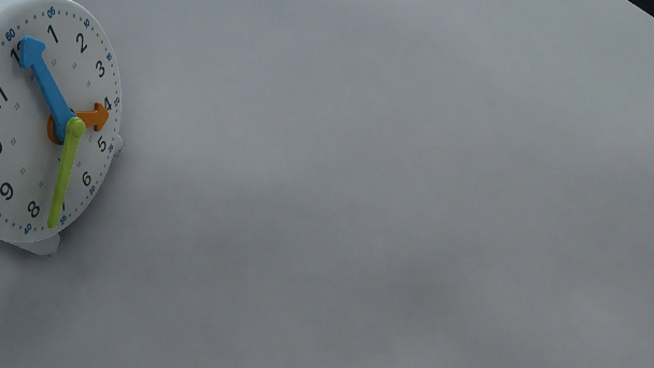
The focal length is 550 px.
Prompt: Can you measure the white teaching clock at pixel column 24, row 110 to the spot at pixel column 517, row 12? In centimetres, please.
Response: 37

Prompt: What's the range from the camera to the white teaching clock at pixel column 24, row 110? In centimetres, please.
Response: 19

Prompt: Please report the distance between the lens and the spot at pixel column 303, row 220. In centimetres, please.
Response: 28

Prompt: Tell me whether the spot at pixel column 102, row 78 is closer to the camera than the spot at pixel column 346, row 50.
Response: Yes.

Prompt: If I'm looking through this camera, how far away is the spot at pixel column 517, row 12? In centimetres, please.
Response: 44

